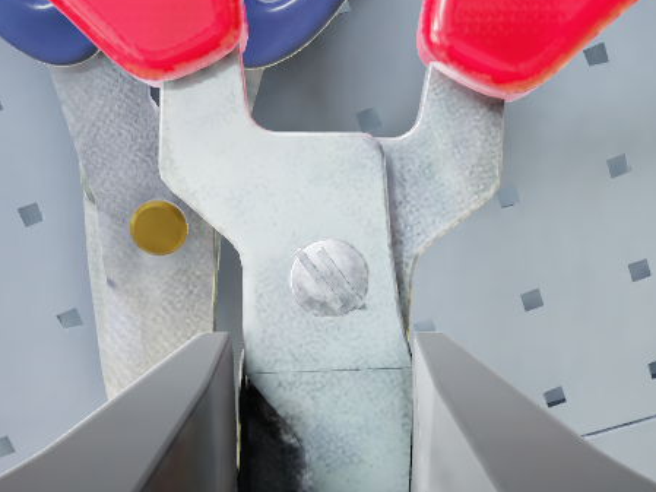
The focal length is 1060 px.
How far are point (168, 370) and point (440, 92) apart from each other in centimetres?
3.5

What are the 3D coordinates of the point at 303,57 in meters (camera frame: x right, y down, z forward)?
(-0.005, -0.038, 0.213)

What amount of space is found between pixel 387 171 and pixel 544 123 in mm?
134

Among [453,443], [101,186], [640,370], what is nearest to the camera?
[453,443]

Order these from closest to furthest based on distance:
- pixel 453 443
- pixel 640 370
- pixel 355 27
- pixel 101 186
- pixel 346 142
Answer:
pixel 453 443
pixel 346 142
pixel 101 186
pixel 355 27
pixel 640 370

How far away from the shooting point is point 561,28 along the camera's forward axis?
0.088 metres

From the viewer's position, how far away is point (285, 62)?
213 millimetres

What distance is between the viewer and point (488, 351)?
234 millimetres

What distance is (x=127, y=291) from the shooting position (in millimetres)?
189

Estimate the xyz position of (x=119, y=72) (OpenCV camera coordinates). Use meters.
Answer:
(-0.035, -0.029, 0.177)

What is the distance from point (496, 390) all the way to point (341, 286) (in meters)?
0.023

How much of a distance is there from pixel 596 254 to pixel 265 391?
0.501ft

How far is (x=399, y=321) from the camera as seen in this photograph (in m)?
0.091

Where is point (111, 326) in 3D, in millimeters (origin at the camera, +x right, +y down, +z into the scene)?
(-39, 15, 193)

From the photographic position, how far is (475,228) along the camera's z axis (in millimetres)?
226

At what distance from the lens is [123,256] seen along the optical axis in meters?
0.187

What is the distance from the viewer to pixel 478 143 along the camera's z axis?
9.3 cm

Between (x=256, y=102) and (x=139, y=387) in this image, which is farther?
(x=256, y=102)

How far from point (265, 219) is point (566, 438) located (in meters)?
0.038

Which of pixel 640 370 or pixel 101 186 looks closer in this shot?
pixel 101 186

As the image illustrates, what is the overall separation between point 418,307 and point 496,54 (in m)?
0.146

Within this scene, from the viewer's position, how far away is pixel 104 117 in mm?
179

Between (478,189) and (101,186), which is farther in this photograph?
(101,186)
